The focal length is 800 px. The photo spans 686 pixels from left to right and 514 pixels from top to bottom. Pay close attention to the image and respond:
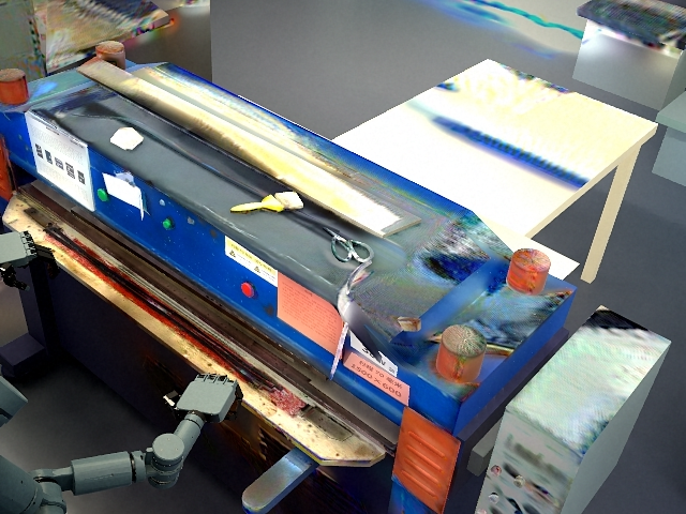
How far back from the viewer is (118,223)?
2195 mm

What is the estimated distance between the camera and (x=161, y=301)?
2.155m

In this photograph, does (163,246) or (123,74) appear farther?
(123,74)

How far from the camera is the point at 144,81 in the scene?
2.389m

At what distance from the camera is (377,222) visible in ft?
6.241

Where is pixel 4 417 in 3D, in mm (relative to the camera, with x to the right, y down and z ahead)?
(-525, 249, 1234)

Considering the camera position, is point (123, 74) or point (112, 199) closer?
point (112, 199)

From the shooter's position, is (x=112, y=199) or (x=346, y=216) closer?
(x=346, y=216)

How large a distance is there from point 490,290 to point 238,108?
957mm

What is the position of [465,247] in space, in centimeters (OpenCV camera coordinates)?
(29.5, -2.2, 191.3)

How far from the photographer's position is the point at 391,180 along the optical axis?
2.084 metres

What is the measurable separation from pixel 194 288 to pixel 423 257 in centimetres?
66.4

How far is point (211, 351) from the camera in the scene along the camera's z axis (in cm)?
201.3

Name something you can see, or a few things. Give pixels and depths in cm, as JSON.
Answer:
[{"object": "long dark strip", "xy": [99, 263], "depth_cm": 225.2}, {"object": "long wooden board", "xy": [327, 187], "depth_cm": 200.4}, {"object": "small off-white slab", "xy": [124, 138], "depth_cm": 213.0}, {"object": "scissors", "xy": [336, 236], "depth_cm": 185.5}, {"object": "yellow brush", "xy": [278, 202], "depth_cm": 194.0}]

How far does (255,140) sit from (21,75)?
797 mm

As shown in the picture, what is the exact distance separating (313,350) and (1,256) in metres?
0.899

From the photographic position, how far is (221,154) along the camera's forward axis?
83.69 inches

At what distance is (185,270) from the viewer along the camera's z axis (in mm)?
2063
